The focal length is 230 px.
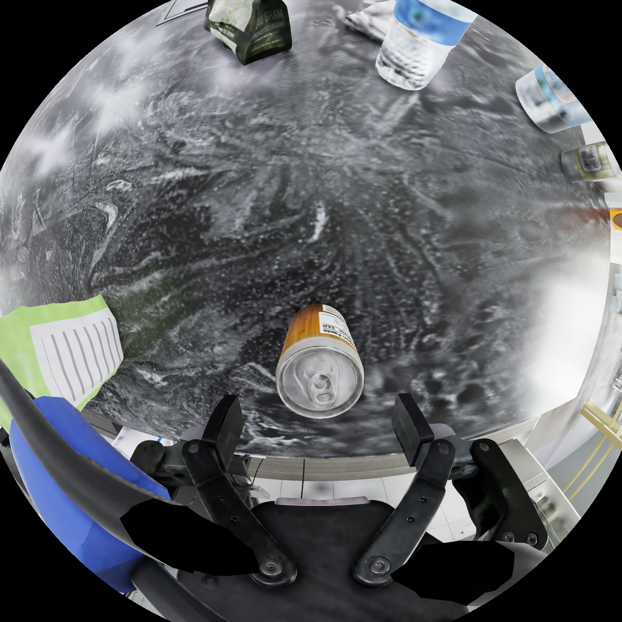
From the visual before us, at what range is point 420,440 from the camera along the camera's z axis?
0.083 meters

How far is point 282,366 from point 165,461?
0.276ft

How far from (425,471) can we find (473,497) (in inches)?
1.49

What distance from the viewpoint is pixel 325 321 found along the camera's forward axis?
172 millimetres

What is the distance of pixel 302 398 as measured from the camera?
5.74 inches

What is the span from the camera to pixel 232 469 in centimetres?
61.6

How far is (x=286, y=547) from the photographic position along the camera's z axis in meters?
0.041

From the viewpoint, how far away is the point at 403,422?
0.351 ft

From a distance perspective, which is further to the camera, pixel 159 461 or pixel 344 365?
pixel 344 365

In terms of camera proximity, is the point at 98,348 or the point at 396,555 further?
the point at 98,348

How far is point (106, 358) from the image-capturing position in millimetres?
214

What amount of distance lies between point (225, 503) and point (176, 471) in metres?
0.035

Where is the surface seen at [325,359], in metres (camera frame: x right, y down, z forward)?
(0.009, 0.029, 0.138)

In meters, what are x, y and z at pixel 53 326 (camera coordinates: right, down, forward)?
(-0.274, 0.016, 0.140)

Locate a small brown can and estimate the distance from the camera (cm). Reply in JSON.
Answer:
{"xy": [329, 360], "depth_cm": 13.9}

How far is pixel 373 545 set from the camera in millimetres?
37

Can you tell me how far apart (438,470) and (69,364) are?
323mm

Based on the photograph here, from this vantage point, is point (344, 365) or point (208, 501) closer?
point (208, 501)
